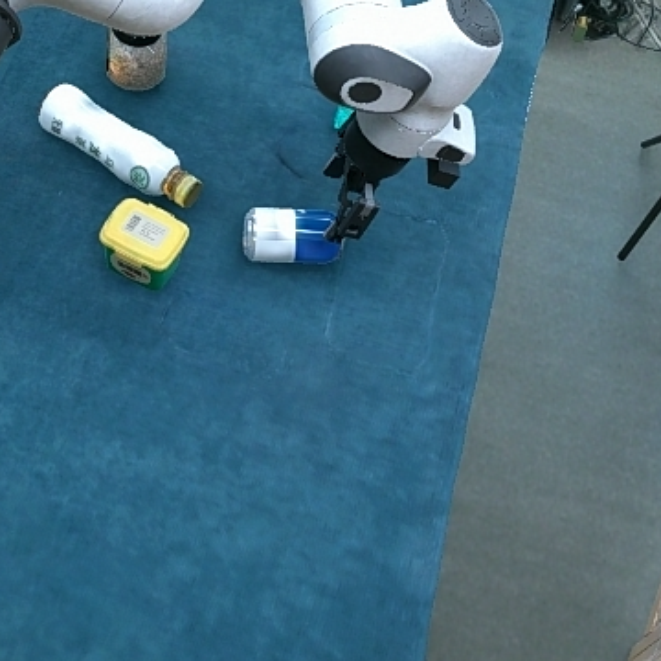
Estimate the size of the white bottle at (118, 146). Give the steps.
Actual span ≈ 20.1 cm
Opposite edges: (44, 98), (178, 185)
Span in pixels = √((178 - 44)² + (185 - 98)²) = 160 px
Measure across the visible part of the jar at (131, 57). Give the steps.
Actual span ≈ 7.6 cm
Opposite edges: (106, 57), (167, 57)
Span in pixels = 167 - 106 = 61 px
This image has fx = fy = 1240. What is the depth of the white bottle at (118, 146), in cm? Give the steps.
Distance = focal length · actual span / span in pixels = 1240 · 20.1 / 160 = 155.8 cm
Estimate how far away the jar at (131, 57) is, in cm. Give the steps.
Distance = focal length · actual span / span in pixels = 1240 · 7.6 / 61 = 154.5 cm
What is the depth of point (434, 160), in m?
1.323
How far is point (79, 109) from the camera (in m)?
1.522
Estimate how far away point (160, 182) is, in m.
1.499
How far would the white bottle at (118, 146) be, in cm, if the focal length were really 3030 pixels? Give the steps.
Distance = focal length · actual span / span in pixels = 3030 · 20.1 / 160 = 380.6 cm
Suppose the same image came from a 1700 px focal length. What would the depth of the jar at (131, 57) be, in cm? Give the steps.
Distance = focal length · actual span / span in pixels = 1700 · 7.6 / 61 = 211.8 cm
